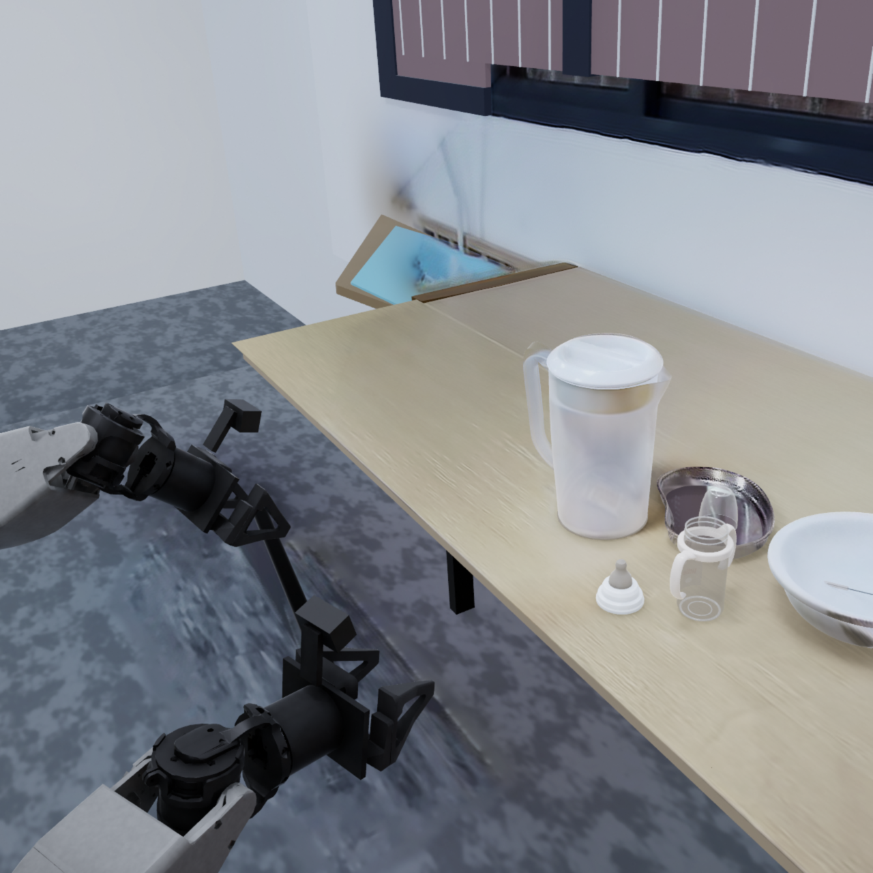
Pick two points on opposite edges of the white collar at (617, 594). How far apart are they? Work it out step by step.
Physical span ≈ 5.0 cm
Edge pixels: (596, 594), (643, 596)
Span in the image = √((643 − 596)² + (596 − 594)²) = 47 px
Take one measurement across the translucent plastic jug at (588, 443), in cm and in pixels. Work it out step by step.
Physical span ≈ 16.0 cm
Edge pixels: (530, 434), (653, 455)
Span in the image = √((653 − 530)² + (455 − 434)²) = 125 px
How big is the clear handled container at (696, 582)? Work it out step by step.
Physical span ≈ 10.9 cm
Edge pixels: (691, 619), (711, 517)
Span in the image = √((711 − 691)² + (619 − 517)²) = 104 px
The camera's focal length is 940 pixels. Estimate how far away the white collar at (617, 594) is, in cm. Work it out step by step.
Distance = focal length × physical span / span in the image = 940 × 5.0 / 47 = 100.0 cm
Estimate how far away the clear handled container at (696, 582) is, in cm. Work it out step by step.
Distance = focal length × physical span / span in the image = 940 × 10.9 / 104 = 98.5 cm
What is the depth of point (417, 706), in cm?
82.0
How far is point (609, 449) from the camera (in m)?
1.071
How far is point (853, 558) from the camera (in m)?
1.040
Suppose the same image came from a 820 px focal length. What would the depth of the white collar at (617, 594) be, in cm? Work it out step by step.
Distance = focal length × physical span / span in the image = 820 × 5.0 / 47 = 87.2 cm
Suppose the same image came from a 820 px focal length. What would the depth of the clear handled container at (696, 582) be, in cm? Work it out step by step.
Distance = focal length × physical span / span in the image = 820 × 10.9 / 104 = 85.9 cm
